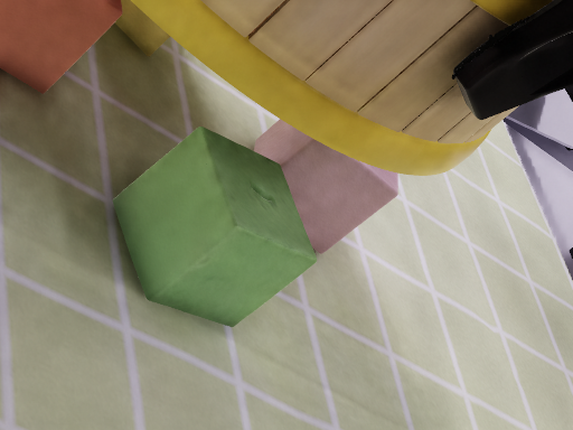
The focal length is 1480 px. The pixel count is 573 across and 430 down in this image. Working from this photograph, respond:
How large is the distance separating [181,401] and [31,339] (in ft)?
0.153

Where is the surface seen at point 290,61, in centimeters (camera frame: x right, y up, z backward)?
(0.1, 3.5, -34.1)

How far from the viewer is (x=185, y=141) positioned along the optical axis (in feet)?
1.297

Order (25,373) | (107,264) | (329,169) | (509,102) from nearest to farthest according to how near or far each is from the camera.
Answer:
(25,373) < (509,102) < (107,264) < (329,169)

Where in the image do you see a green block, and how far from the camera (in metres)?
(208, 215), 0.382 metres

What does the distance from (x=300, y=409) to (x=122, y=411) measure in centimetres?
7.5

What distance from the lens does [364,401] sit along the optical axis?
0.442m

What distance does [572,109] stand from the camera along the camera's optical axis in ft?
3.477

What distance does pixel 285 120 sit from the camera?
1.150 ft

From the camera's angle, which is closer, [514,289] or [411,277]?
[411,277]

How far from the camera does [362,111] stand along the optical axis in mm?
358

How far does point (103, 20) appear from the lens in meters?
0.401

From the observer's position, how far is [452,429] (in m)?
0.472

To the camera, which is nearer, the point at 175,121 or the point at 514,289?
the point at 175,121

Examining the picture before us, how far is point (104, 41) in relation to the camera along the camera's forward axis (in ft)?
1.517

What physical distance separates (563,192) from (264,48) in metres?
0.712

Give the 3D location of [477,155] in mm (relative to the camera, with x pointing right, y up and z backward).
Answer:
(85, 27, -657)
